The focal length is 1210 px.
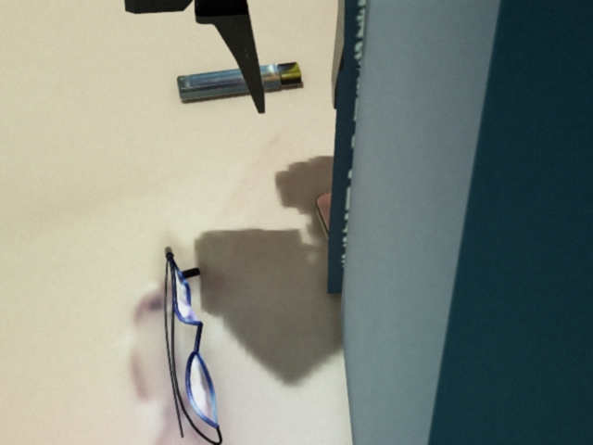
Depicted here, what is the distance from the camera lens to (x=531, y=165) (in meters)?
0.36

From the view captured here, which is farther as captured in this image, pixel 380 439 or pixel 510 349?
pixel 380 439

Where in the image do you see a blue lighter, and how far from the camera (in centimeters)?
[191,90], 86.6 centimeters

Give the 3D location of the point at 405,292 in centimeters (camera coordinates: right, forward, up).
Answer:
(4.4, 48.6, -2.8)

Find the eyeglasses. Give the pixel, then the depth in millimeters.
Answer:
(195, 380), 685 millimeters

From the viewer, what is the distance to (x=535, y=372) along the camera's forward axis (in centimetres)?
41.7

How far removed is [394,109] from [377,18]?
6.7cm

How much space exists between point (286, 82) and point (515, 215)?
52.5 cm

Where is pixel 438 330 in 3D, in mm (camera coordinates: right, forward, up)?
(49, 415, -37)

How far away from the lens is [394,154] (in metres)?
0.51

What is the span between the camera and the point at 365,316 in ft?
2.02

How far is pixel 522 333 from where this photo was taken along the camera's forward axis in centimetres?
40.4

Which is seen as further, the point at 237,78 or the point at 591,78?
the point at 237,78

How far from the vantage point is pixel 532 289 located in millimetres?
391

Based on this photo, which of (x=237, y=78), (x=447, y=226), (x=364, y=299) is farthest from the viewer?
(x=237, y=78)

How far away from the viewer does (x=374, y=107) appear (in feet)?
1.87

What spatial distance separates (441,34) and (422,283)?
95mm

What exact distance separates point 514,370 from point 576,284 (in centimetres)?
4.3

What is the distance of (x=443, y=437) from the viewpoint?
0.44 m
